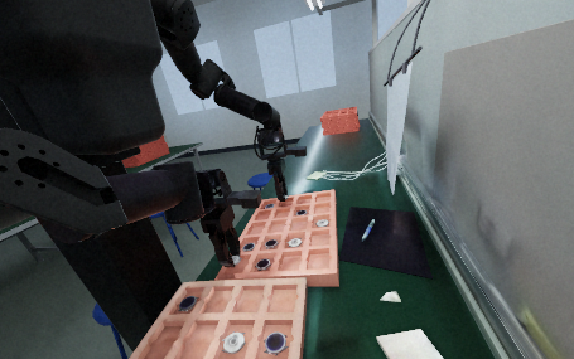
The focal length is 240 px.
Relative to the camera, the white rectangular block at (411,345) sits at a depth of 15.7 in.
A string stretched from the surface at (68,116) to the black mat at (386,241) would measure 31.1 in.
Measured from the camera, the black mat at (386,241) is 27.4 in away.
The image puts the hanging paper sheet at (394,97) at a depth of 26.6 in.
In the comparison between the surface at (464,263) and the surface at (68,116), the closer to the camera is the surface at (68,116).
By my estimate, the surface at (78,132) is 17.0 in from the camera.
Between the surface at (505,59) and the surface at (268,141), the one that lies farther from the camera is the surface at (268,141).
